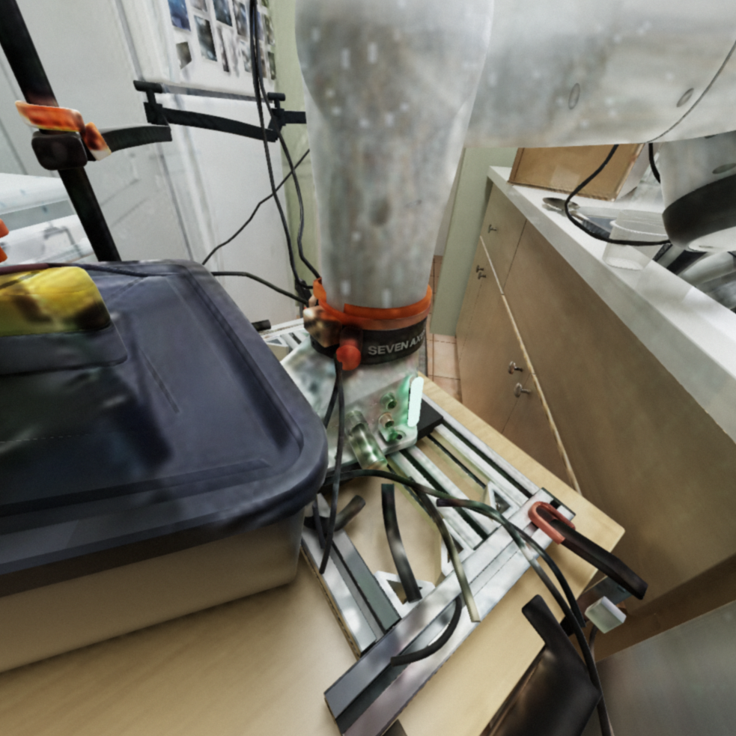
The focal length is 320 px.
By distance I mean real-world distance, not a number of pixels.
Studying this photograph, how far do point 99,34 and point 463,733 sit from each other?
1350 millimetres

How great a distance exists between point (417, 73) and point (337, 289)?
17.2cm

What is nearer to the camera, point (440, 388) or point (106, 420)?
point (106, 420)

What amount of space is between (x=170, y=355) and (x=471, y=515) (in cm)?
30.8

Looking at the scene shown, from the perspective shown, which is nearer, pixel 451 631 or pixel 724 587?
pixel 451 631

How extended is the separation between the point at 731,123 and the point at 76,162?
1.902ft

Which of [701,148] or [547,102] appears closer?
[547,102]

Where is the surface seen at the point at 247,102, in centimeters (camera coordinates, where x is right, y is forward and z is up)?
(-42.1, 113.6, 93.0)

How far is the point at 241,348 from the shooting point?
253mm

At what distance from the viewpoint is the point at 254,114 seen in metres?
1.187

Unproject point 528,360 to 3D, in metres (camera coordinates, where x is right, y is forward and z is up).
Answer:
(0.370, 0.737, 0.017)

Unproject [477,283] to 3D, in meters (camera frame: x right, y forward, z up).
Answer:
(0.490, 1.432, 0.377)

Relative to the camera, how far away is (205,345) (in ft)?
0.827

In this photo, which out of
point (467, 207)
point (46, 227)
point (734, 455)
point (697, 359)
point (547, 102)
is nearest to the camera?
point (547, 102)

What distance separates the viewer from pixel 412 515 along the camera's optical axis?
1.166 feet

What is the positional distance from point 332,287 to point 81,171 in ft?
1.081

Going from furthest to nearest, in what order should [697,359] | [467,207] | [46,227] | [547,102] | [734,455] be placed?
[467,207] → [46,227] → [697,359] → [734,455] → [547,102]

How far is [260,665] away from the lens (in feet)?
0.820

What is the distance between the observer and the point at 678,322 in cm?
32.6

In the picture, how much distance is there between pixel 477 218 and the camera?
1592 millimetres

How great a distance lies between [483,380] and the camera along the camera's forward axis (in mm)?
1077

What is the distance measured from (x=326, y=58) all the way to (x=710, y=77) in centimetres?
23.3

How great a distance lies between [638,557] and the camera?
0.344 m
